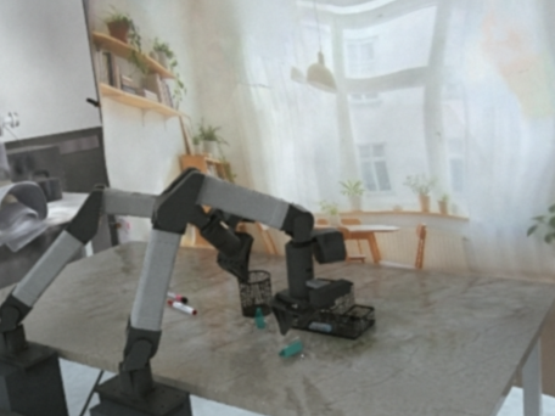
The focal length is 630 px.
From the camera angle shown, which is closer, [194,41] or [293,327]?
[293,327]

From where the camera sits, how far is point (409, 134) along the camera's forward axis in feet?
5.571

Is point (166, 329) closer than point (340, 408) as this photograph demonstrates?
No

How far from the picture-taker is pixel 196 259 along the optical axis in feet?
7.116

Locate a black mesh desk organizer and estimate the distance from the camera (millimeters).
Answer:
(356, 327), 1421 millimeters

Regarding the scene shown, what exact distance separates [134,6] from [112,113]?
0.427 metres

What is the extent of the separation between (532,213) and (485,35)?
1.495ft

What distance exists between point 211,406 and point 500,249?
4.920 ft

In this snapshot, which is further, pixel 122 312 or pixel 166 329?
pixel 122 312

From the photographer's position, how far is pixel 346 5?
1.626 metres

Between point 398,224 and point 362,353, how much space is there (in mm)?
579

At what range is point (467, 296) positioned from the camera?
1609 mm

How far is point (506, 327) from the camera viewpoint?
1.409 metres

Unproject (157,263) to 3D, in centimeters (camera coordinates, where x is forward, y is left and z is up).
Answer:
(119.8, 22.8, -10.5)

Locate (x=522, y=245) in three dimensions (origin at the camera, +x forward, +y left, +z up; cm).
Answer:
(162.6, -63.4, -9.6)

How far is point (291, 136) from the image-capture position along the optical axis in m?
1.939

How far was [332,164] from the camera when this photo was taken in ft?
6.049

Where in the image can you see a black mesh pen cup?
(264, 309)

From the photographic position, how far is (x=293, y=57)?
182.7cm
